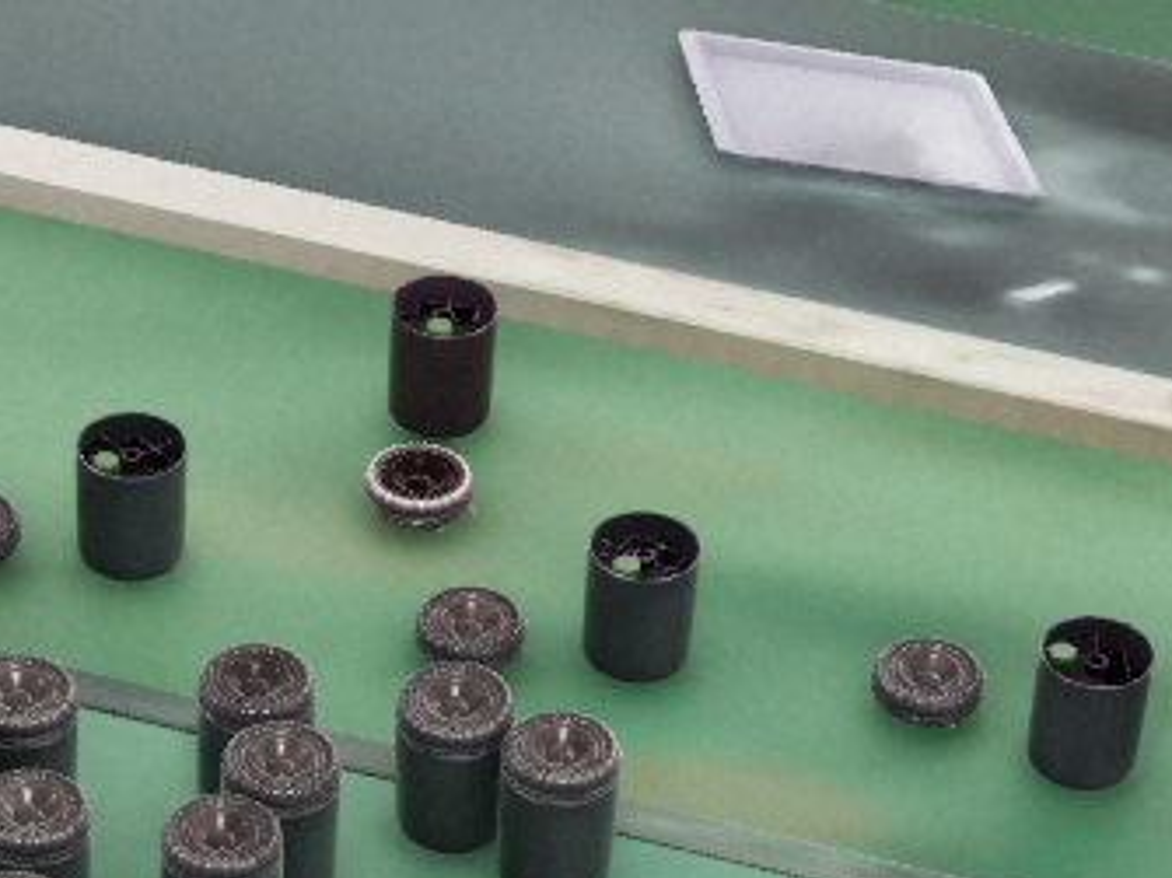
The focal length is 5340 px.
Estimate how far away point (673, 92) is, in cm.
329.8
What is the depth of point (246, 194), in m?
3.20
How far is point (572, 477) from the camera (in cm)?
304.6
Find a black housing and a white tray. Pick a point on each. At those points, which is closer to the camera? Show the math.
Black housing: pixel (120, 484), depth ≈ 290.8 cm
White tray: pixel (862, 103), depth ≈ 329.4 cm
Comparison: 290.8 < 329.4
Answer: black housing
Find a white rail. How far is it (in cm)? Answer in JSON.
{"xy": [1170, 411], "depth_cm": 307.5}
